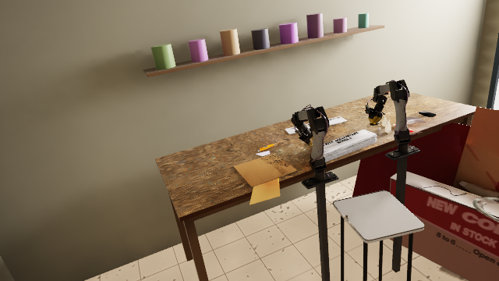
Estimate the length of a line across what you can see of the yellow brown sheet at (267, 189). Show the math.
Actual span ≈ 17.0 cm
Opposite edges: (251, 194), (279, 187)
Span in pixels = √((279 − 251)² + (194 − 187)²) = 29 px
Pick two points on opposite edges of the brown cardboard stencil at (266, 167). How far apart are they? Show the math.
Actual span ≈ 32.7 cm
Opposite edges: (242, 176), (286, 161)
Span in pixels = √((286 − 242)² + (176 − 161)²) = 46 px
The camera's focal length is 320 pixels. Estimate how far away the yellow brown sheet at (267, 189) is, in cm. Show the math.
Depth = focal length × actual span / span in pixels = 320 × 17.0 / 29 = 187.6 cm
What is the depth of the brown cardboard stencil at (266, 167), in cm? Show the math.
Depth = focal length × actual span / span in pixels = 320 × 32.7 / 46 = 227.5 cm
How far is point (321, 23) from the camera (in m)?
2.776
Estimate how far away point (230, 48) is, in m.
2.520
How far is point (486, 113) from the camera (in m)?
2.245
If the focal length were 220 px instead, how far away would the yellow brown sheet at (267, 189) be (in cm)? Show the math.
Depth = focal length × actual span / span in pixels = 220 × 17.0 / 29 = 129.0 cm
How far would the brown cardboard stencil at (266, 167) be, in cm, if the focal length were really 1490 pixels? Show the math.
Depth = focal length × actual span / span in pixels = 1490 × 32.7 / 46 = 1059.2 cm
